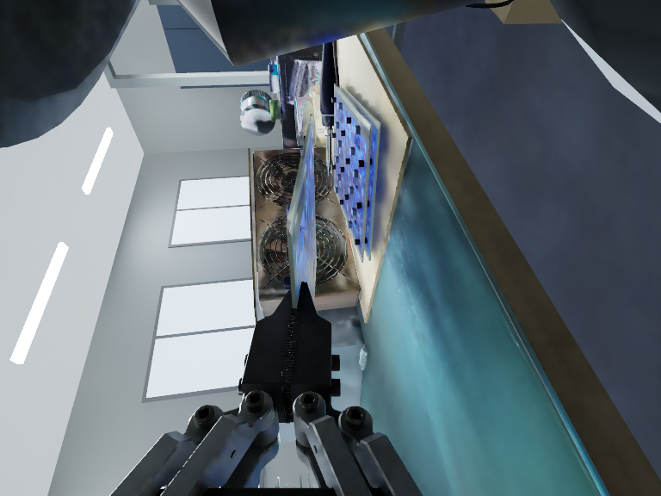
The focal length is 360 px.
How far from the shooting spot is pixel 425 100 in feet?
0.843

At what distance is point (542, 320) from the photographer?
0.148 metres

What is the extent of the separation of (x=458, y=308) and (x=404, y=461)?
0.201m

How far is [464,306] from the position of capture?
0.182 meters

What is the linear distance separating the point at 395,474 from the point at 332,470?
0.044 ft

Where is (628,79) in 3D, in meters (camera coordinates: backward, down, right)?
(-0.017, -0.008, 0.014)

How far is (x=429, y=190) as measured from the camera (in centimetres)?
21.3

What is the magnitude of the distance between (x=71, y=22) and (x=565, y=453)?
17.6 cm

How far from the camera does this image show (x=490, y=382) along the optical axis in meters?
0.164

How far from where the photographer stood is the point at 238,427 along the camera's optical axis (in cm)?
8.6

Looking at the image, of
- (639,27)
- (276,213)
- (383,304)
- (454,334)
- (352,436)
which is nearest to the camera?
(639,27)

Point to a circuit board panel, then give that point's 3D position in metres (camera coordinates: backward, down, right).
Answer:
(296,251), at (-0.135, 0.001, -0.013)

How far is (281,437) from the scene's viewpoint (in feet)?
1.775

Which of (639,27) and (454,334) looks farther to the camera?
(454,334)

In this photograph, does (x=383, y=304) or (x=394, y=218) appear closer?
(x=394, y=218)

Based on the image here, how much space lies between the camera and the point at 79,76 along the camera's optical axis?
63 mm

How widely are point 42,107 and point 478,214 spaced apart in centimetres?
17.9

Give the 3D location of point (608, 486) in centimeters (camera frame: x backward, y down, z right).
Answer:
(-11.2, 7.5, 8.7)
